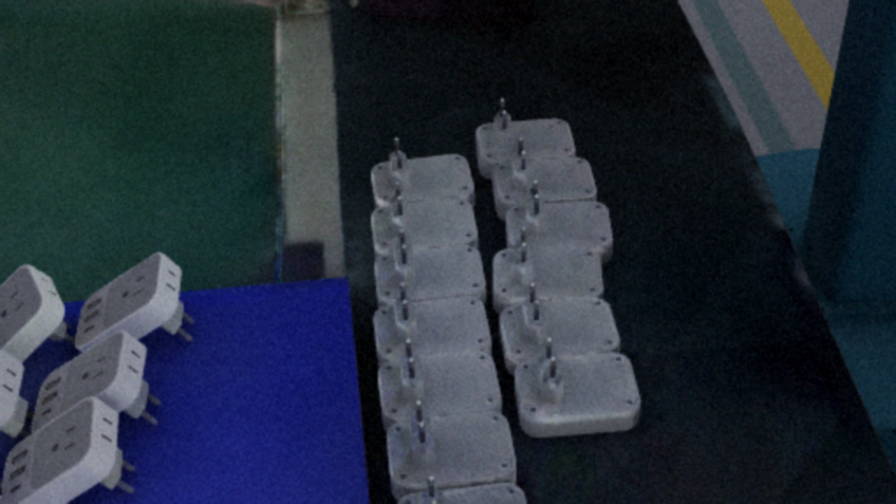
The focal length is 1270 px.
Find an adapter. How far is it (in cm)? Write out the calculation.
Pixel: (455, 230)
Opposite edges: (371, 222), (472, 211)
Size in pixels = √((472 − 371)² + (222 − 211)²) = 102 px
Actual size ≈ 8.4 cm
Distance from the camera = focal length × actual size / size in pixels = 1270 × 8.4 / 102 = 104.6 cm
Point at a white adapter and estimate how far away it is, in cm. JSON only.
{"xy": [112, 312], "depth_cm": 93.1}
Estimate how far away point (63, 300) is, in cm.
102.5
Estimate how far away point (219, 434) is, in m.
0.888
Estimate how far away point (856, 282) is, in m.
1.599
